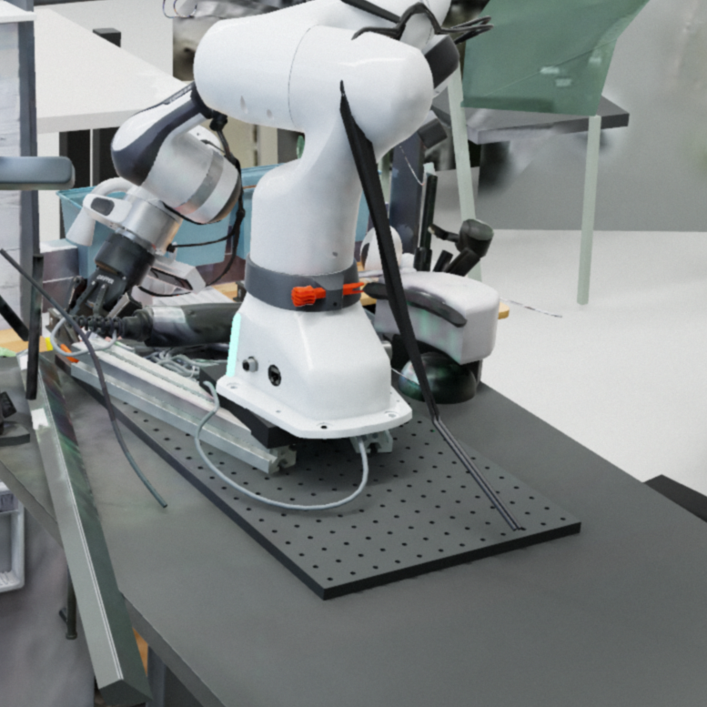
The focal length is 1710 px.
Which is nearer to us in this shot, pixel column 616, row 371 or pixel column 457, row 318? Pixel column 457, row 318.
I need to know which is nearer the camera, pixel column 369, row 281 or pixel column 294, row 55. Pixel column 294, row 55.
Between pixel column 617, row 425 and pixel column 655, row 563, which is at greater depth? Pixel column 617, row 425.
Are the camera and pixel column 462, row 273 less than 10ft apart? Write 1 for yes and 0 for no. 1
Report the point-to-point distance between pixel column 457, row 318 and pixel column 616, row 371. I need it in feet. 6.9ft.
